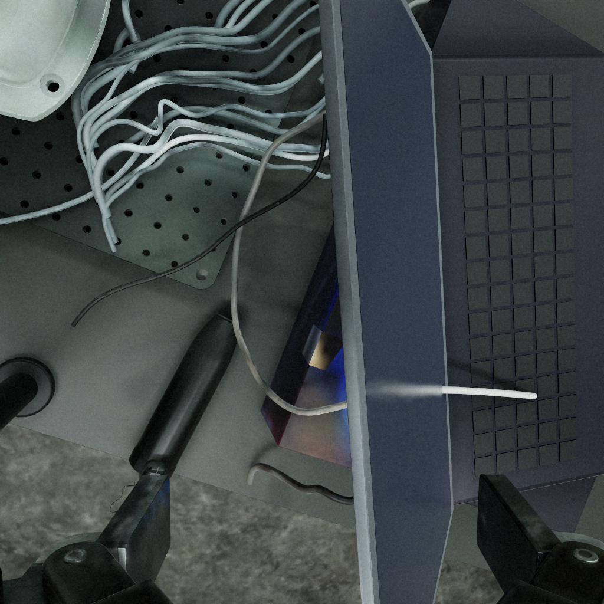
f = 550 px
Depth estimate for point (534,373), please. -> approximately 0.429m
In this image, is point (308,300) over 1m away from the camera? Answer yes or no. -> no
Report the depth value at point (306,82). -> approximately 0.497m
Work out how far point (534,373) is from the black cylinder seen at (211,341). -> approximately 0.263m
Let me know the depth of the black cylinder seen at (211,341). -> approximately 0.466m
Report the point-to-point distance between point (513,456) and point (337,211). -> approximately 0.336m
Which of point (466,462) and point (337,211) is the camera farther from? -> point (466,462)
From this vantage point, how far off is point (519,423)? -> approximately 0.431m
